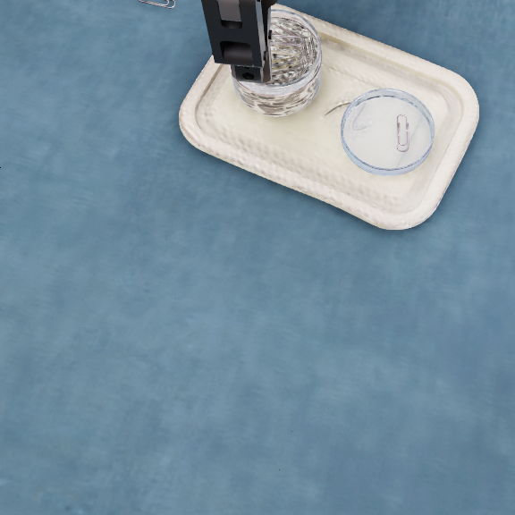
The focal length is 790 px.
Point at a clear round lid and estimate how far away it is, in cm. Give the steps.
Pixel: (362, 119)
Endpoints: (340, 132), (434, 132)
Size in pixels = 434 - 340 = 94 px
True size: about 6.1 cm
Distance = focal length * true size / size in pixels = 790 * 6.1 / 94 = 51.3 cm
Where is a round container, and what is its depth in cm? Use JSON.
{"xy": [282, 97], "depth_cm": 49.7}
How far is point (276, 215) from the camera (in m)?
0.500
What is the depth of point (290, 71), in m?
0.499
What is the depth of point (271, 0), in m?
0.389
